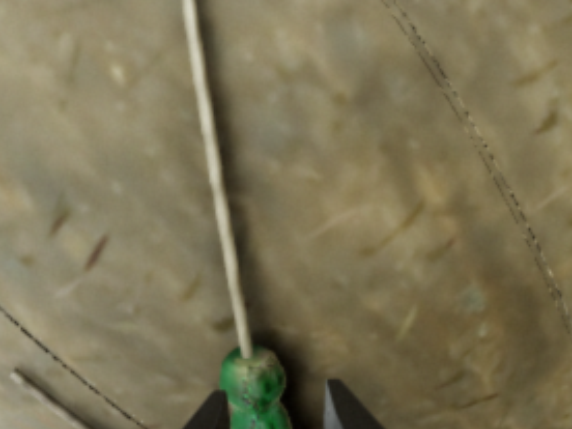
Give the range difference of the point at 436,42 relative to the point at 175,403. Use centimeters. -4.1 centimeters
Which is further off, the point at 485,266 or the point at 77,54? the point at 485,266
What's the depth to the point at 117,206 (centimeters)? 14.3 centimeters
